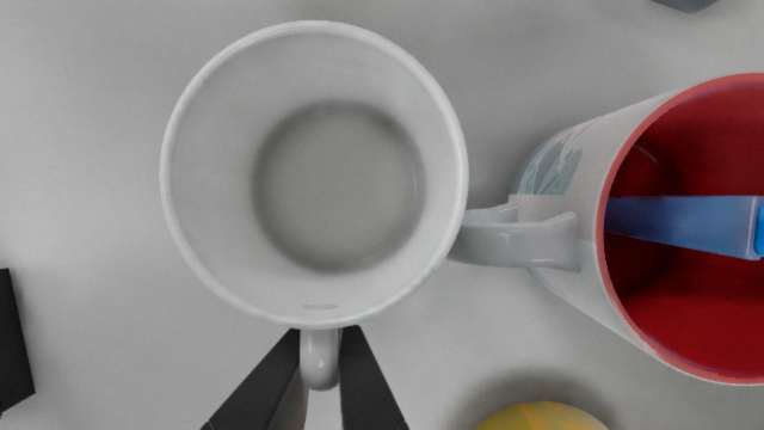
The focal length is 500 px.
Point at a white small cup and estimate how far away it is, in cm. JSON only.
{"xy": [314, 173], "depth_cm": 14.9}
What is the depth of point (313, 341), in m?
0.100
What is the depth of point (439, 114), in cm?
9.6
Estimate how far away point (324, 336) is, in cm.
10.1
